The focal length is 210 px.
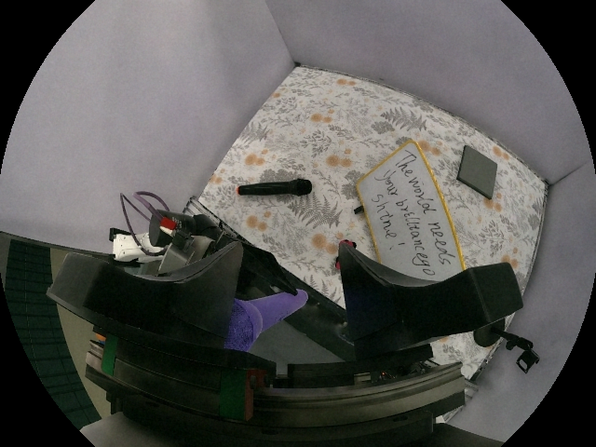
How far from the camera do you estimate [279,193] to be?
58.2cm

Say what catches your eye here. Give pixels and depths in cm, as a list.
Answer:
- black microphone (265, 188): 58.5 cm
- dark grey square block (475, 166): 43.9 cm
- black stand (487, 332): 33.8 cm

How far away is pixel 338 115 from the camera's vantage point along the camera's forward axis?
2.015ft

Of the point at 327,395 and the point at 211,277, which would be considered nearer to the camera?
the point at 327,395

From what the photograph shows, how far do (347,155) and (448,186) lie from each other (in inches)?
12.26

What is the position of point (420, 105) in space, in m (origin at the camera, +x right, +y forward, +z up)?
(0.413, 0.537, 0.397)

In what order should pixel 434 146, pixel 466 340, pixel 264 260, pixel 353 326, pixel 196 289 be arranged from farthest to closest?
pixel 434 146 → pixel 466 340 → pixel 264 260 → pixel 353 326 → pixel 196 289

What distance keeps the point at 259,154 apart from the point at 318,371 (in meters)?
0.687

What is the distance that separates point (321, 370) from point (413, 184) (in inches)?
15.99

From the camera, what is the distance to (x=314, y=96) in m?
0.659

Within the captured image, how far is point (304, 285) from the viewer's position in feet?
1.779

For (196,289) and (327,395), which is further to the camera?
(196,289)

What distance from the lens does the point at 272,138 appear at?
0.668 metres

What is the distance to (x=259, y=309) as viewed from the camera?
6.84 inches

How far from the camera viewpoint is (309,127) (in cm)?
63.5

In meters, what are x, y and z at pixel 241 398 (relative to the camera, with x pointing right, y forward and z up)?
(-0.007, 0.020, -0.023)

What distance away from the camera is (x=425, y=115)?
0.527m

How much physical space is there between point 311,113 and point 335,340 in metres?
0.709
